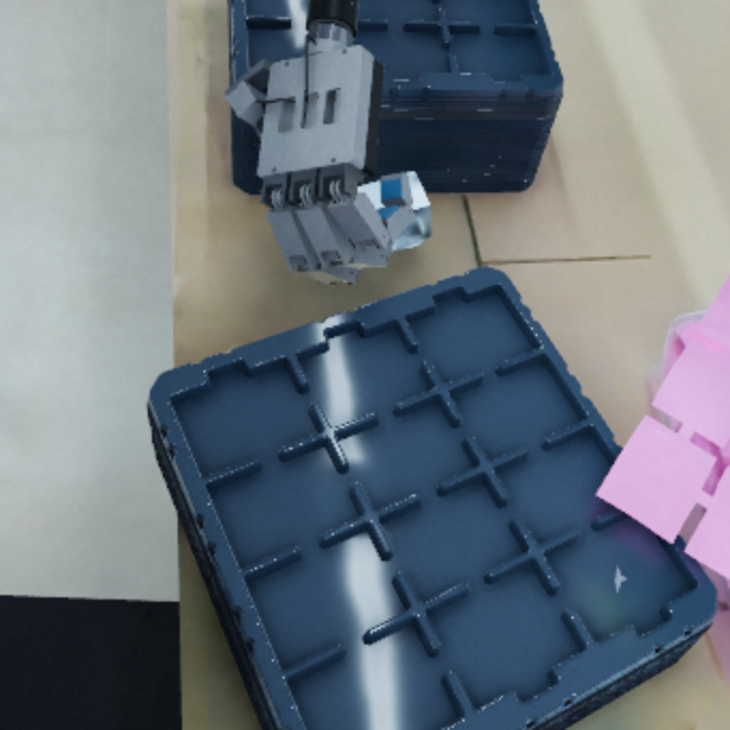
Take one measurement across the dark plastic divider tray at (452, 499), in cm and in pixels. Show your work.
Real span ≈ 34.6 cm
Opposite edges: (225, 607), (622, 448)
Apparent span = √((622 − 225)² + (607 − 448)²) = 428 px
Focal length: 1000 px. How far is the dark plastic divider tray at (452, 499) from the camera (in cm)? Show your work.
Distance from the camera = focal length × real span / apparent span = 1000 × 34.6 / 428 = 80.8 cm
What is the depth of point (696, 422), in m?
0.89
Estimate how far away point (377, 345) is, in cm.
90.6
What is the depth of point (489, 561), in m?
0.80
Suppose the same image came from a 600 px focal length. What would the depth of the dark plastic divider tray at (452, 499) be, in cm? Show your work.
Distance from the camera = focal length × real span / apparent span = 600 × 34.6 / 428 = 48.5 cm
